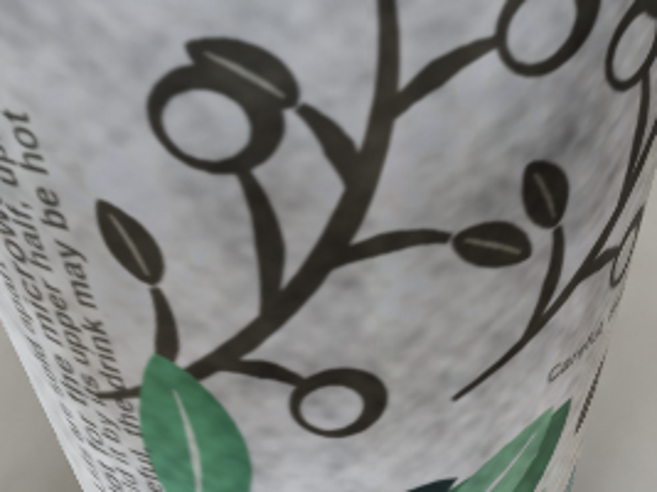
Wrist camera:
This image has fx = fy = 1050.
### Tell me the distance from the viewpoint to pixel <70, 254>. I need it in centimetres. Tell me briefly.
Approximately 8 centimeters.

### Where along the depth axis is pixel <35, 62>, counting from the camera? I need it in centimetres. Answer in a sentence.
Pixel <35, 62> sits about 7 centimeters away.

### Work out how far pixel <153, 279> is from the camera's viewpoint. I need it in centimetres. Answer in a sentence.
It's 8 centimeters away.

### For this photo, is pixel <340, 434> or pixel <279, 119> closer to the camera? Answer in a sentence.
Pixel <279, 119> is nearer the lens.

### How far is pixel <70, 254> from pixel <340, 434>? I need it in centimetres. Tell me briefly.
Best guess: 3 centimeters.

### Say the depth of pixel <422, 43>. I need it in centimetres. Answer in a sentence.
It's roughly 7 centimeters from the lens.

### What's the camera's distance to pixel <584, 60>? I need it in centimetres. Tell me briefly.
7 centimeters from the camera.

